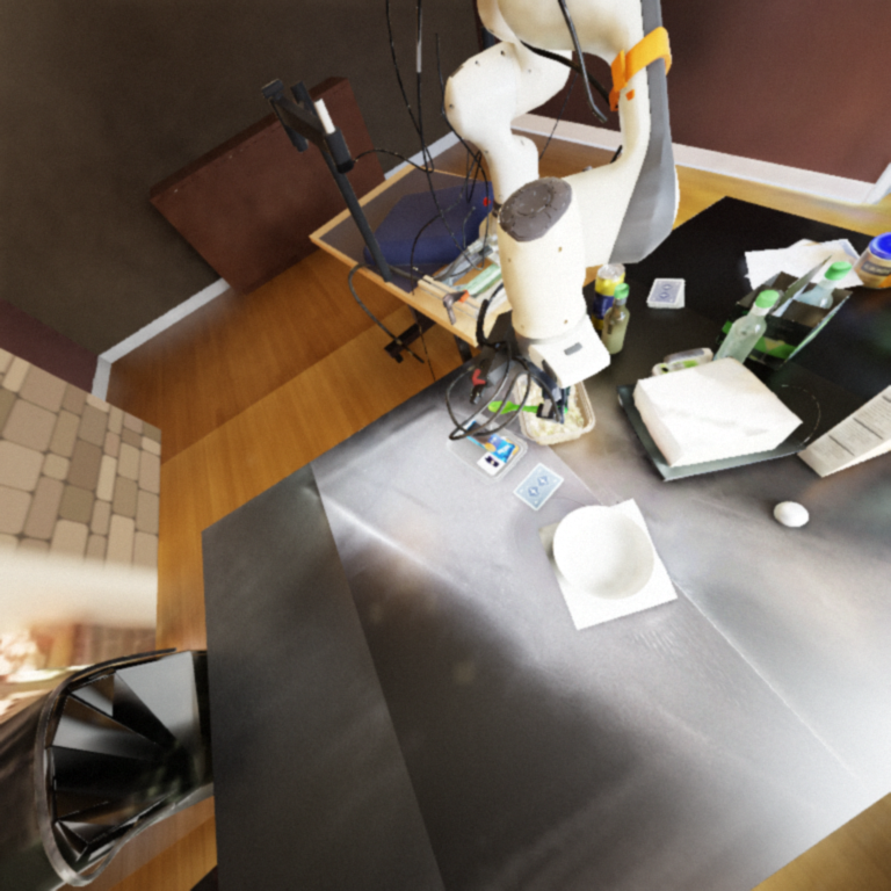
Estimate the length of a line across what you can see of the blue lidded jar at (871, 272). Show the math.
Physical size ≈ 7.3 cm
Edges: (871, 252), (871, 288)
Size in pixels = 288 − 252 = 36 px
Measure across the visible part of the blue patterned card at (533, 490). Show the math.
Physical size ≈ 8.7 cm
Edges: (524, 502), (551, 471)
Size in pixels = √((551 − 524)² + (502 − 471)²) = 41 px
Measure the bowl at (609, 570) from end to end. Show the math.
Physical size ≈ 15.4 cm
Edges: (604, 505), (604, 600)
Size in pixels = 600 − 505 = 95 px
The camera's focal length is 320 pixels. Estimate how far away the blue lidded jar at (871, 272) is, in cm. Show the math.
Depth = focal length × physical size / size in pixels = 320 × 7.3 / 36 = 64.9 cm
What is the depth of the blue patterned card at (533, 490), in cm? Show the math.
Depth = focal length × physical size / size in pixels = 320 × 8.7 / 41 = 67.9 cm
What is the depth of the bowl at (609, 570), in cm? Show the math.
Depth = focal length × physical size / size in pixels = 320 × 15.4 / 95 = 51.9 cm
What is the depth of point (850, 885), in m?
0.754
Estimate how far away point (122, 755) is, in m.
0.539
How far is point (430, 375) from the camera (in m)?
1.948
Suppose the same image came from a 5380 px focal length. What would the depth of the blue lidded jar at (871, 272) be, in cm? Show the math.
Depth = focal length × physical size / size in pixels = 5380 × 7.3 / 36 = 1090.9 cm
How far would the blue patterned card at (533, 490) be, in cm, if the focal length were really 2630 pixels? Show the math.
Depth = focal length × physical size / size in pixels = 2630 × 8.7 / 41 = 558.1 cm
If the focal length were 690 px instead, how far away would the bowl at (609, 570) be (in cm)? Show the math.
Depth = focal length × physical size / size in pixels = 690 × 15.4 / 95 = 111.9 cm
